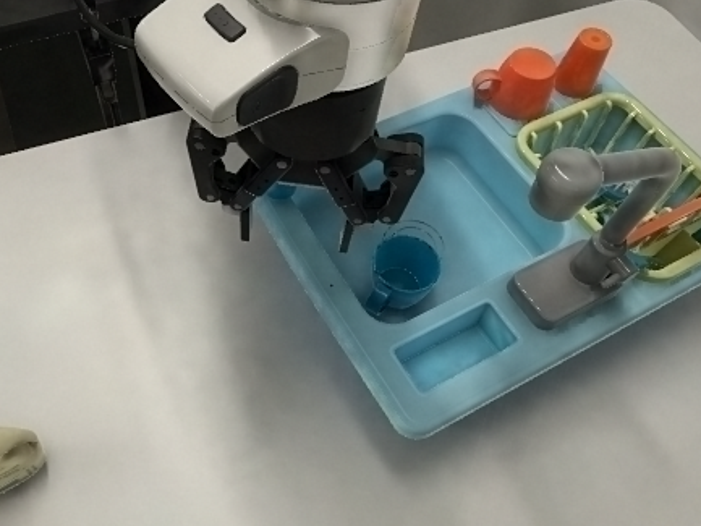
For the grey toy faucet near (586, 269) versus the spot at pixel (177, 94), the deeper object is the grey toy faucet near (586, 269).
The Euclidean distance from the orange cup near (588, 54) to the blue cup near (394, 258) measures 256 mm.
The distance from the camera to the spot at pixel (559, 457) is 575 mm.
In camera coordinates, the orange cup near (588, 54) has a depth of 630 mm.
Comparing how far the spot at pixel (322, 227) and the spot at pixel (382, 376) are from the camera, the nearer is the spot at pixel (382, 376).
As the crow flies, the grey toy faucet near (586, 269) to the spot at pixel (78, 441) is 430 mm.
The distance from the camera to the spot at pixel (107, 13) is 667 mm.
